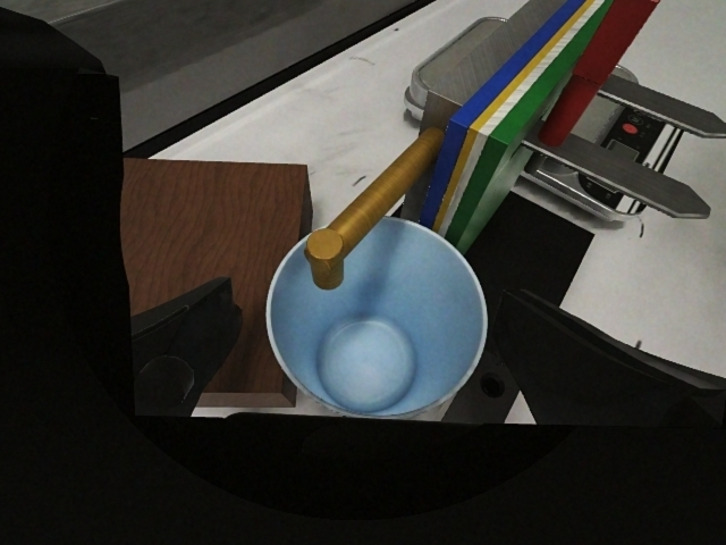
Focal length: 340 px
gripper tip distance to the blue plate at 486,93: 8.0 cm
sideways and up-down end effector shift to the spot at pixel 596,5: right by 9.0 cm; up by 10.4 cm
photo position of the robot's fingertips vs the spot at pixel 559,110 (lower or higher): lower
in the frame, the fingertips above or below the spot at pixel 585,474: above
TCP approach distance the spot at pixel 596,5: 6.2 cm
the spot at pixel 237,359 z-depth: 14.2 cm
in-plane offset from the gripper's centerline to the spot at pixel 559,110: right by 6.0 cm; up by 6.6 cm
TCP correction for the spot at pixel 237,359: left by 5.5 cm; down by 2.9 cm
